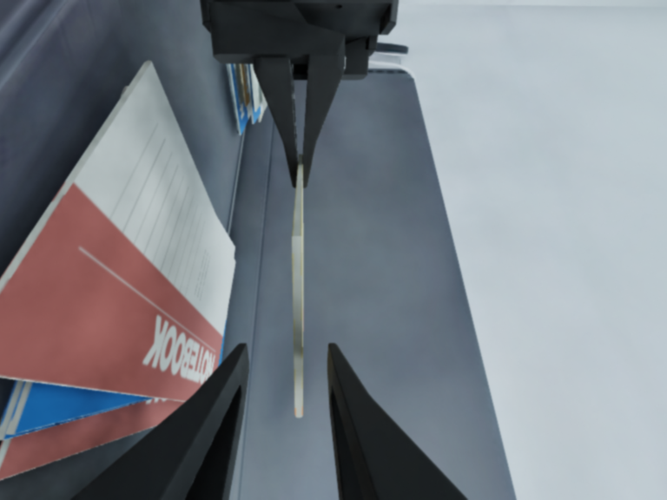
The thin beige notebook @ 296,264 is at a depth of 9 cm.
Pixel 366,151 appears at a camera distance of 51 cm.
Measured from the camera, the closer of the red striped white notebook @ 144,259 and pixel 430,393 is the red striped white notebook @ 144,259.
